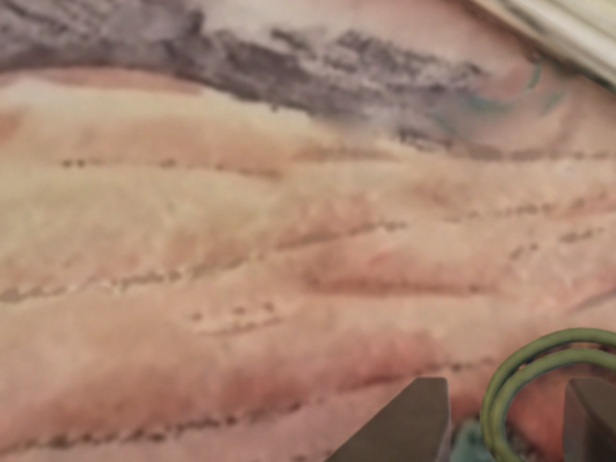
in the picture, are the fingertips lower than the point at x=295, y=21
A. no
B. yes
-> B.
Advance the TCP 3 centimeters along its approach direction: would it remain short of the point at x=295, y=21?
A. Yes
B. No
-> A.
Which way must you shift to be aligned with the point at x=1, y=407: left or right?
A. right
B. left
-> B.
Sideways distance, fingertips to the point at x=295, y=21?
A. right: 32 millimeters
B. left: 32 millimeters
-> B.
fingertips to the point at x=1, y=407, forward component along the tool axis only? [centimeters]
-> 1.3 centimeters
